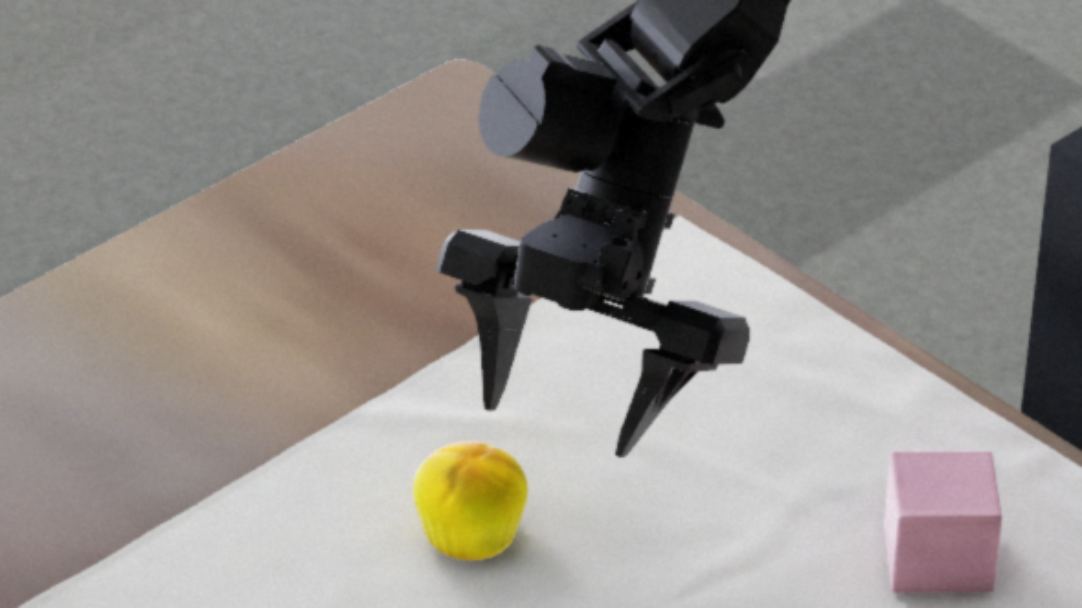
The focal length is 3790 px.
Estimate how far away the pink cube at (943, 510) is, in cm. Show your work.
True span: about 8.5 cm
Edge pixels: (943, 451), (943, 593)
Span in the image = 593 - 451 = 142 px
Distance = focal length * true span / span in the image = 3790 * 8.5 / 142 = 226.9 cm
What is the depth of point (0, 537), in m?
2.315
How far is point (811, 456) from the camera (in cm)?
238.6
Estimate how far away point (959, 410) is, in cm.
242.2
